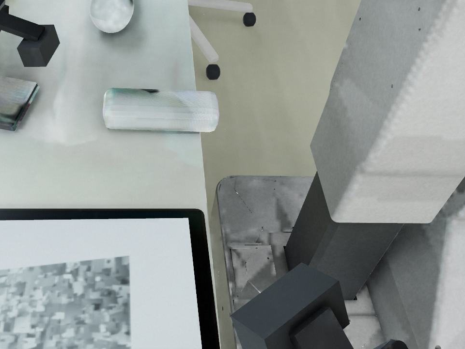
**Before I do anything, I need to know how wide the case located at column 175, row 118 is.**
46 mm.

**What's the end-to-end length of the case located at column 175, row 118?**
127 mm.

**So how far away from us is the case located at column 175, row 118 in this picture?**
592 mm.

